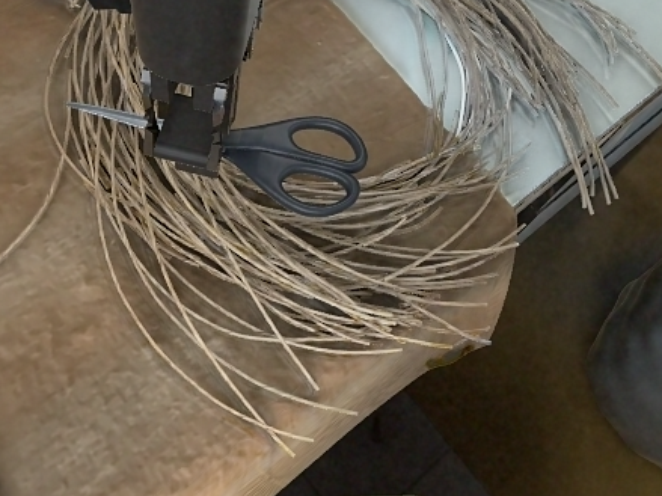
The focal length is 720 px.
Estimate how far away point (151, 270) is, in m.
0.421
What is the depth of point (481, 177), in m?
0.479
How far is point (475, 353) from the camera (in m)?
1.167
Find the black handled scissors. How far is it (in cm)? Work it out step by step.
Position in the image: (254, 151)
Opposite edges: (237, 166), (364, 166)
Size in pixels = 364 - 237 = 127 px
Real size ≈ 6.9 cm
Distance = focal length * real size / size in pixels = 720 * 6.9 / 127 = 39.1 cm
